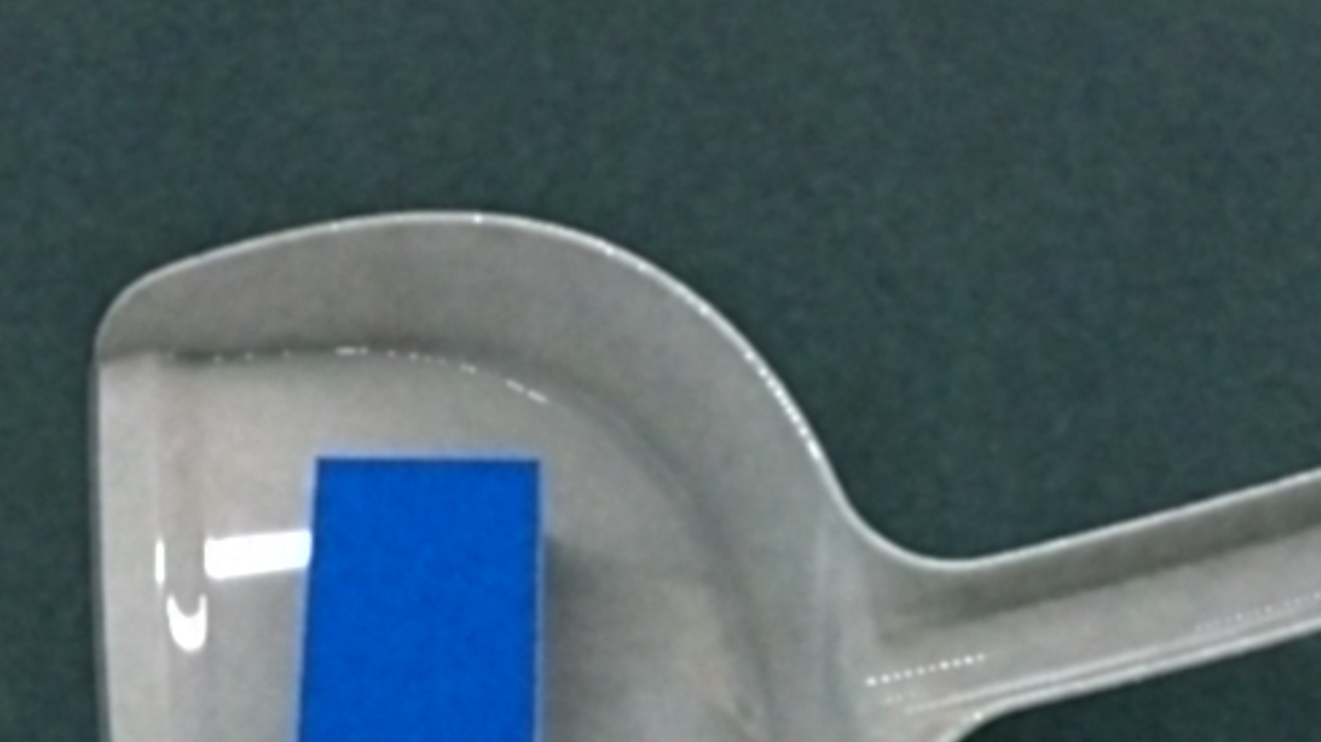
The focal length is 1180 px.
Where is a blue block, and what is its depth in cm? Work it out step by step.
Pixel: (437, 662)
Edges: (299, 702), (540, 705)
Apparent size = sqrt((540 - 299)^2 + (705 - 702)^2) = 241 px
True size: about 4.5 cm
Distance from the camera = focal length * true size / apparent size = 1180 * 4.5 / 241 = 22.0 cm
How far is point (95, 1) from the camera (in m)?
0.332
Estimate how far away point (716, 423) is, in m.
0.243
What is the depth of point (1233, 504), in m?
0.189
